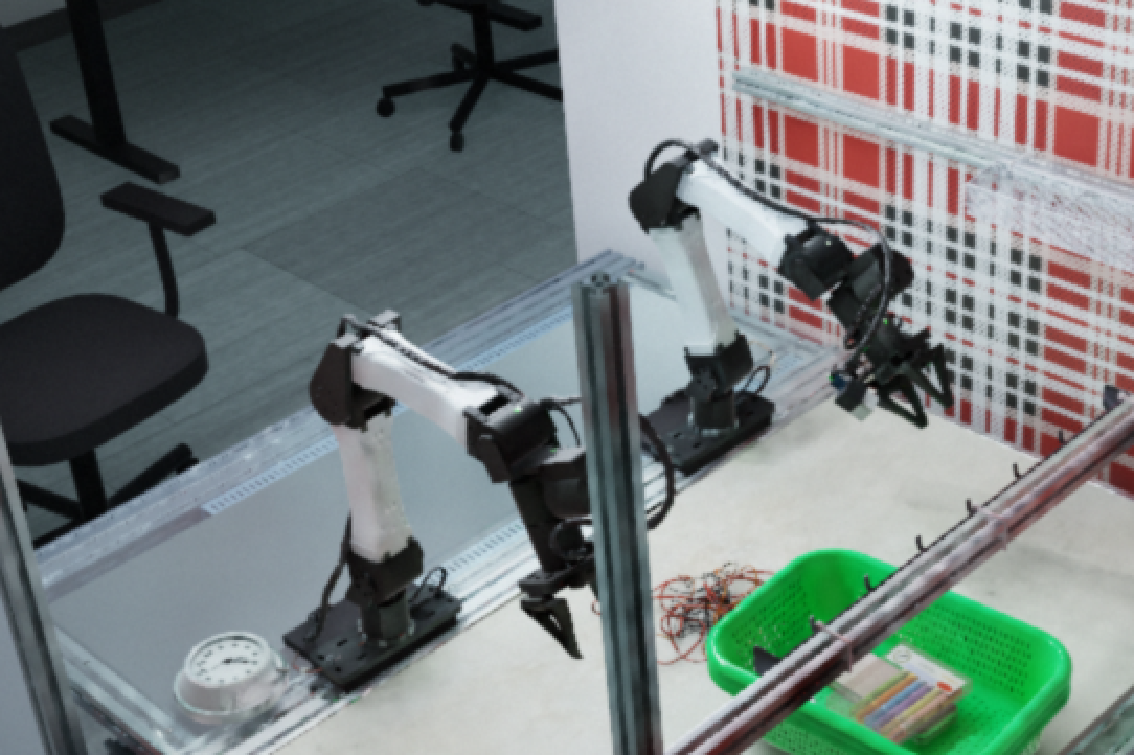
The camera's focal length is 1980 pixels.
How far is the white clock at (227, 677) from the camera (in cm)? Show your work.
True size: about 13.7 cm
Endpoints: (176, 677), (288, 677)
Size in the image = 288 - 176 = 112 px
Depth = focal length * true size / size in the image = 1980 * 13.7 / 112 = 242.2 cm
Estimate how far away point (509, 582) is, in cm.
261.1
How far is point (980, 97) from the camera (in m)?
2.68
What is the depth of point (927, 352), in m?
2.53
